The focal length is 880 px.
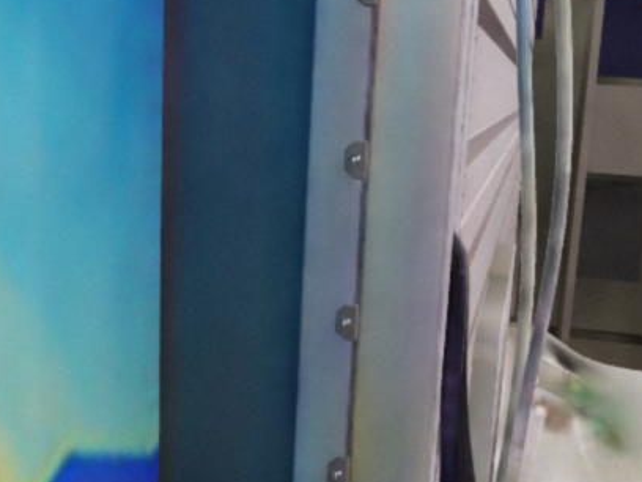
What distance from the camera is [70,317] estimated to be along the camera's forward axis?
18.7 cm

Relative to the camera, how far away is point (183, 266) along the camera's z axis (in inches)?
9.02

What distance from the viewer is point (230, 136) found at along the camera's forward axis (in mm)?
221

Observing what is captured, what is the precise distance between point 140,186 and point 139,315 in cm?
3.2

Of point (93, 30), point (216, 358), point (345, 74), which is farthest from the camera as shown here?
point (216, 358)

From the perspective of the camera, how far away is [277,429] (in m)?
0.230

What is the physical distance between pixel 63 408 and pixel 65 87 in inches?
2.57

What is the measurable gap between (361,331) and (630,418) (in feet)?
0.886

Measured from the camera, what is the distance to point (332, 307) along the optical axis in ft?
0.714

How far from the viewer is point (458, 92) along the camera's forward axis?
8.02 inches

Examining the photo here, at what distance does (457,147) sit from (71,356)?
0.326 feet

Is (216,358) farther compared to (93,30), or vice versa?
(216,358)

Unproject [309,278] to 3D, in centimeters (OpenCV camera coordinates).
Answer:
(-0.3, 0.9, 21.8)

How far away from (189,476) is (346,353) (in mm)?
58

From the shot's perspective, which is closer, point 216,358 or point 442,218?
point 442,218

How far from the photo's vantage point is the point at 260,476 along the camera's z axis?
9.20 inches

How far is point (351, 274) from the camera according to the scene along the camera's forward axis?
0.215 meters

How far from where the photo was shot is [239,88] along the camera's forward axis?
0.715 ft

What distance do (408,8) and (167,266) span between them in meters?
0.089

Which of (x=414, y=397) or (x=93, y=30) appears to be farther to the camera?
(x=414, y=397)

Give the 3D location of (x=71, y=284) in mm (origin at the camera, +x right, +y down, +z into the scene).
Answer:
(-51, 9, 186)

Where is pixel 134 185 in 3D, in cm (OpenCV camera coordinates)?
(-4.3, -1.3, 21.1)

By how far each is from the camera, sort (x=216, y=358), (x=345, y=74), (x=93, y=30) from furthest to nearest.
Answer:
(x=216, y=358)
(x=345, y=74)
(x=93, y=30)
